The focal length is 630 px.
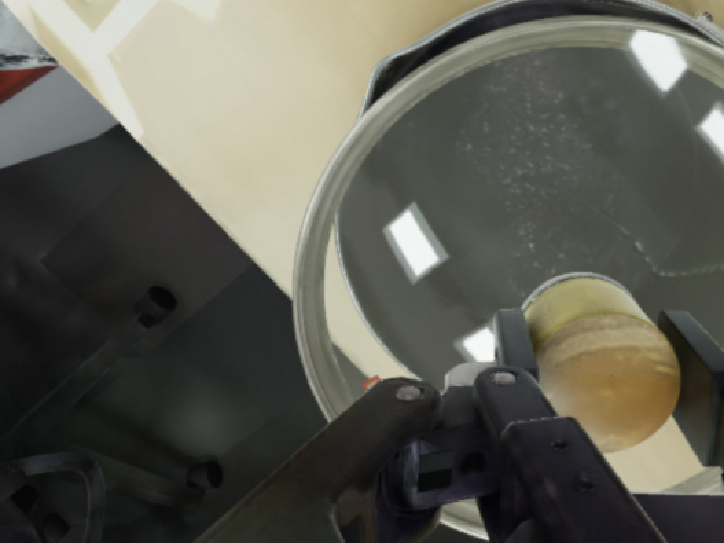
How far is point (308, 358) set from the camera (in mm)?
202

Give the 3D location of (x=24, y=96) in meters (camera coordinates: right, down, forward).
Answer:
(-0.300, -0.157, 0.588)

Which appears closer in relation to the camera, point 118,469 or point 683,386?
point 683,386

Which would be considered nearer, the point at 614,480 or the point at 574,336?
the point at 614,480

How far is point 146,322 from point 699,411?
1.114m

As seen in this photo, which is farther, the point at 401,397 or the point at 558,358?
the point at 558,358

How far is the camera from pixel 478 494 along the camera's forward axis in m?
0.118

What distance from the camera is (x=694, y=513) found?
0.272ft

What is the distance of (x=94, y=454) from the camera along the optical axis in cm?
125.3

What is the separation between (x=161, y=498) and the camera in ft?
4.138

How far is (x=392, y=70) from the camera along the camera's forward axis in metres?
0.213

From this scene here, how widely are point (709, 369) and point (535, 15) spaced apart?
18.9 cm

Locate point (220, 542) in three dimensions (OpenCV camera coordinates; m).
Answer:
(-0.017, 0.034, 0.083)

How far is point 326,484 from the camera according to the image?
92 millimetres

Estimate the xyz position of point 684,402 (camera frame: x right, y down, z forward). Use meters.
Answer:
(0.073, 0.030, 0.137)

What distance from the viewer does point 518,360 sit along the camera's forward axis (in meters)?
0.130

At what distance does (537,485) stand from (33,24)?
31.3cm

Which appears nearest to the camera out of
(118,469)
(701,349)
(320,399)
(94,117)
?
(701,349)

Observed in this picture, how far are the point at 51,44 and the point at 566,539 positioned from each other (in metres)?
0.316

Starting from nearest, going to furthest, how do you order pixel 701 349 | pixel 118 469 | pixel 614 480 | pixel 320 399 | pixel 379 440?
pixel 614 480
pixel 379 440
pixel 701 349
pixel 320 399
pixel 118 469

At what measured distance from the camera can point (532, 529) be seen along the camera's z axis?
0.085 m

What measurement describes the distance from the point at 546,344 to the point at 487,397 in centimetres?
3.5

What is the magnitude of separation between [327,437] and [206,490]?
131.0 cm
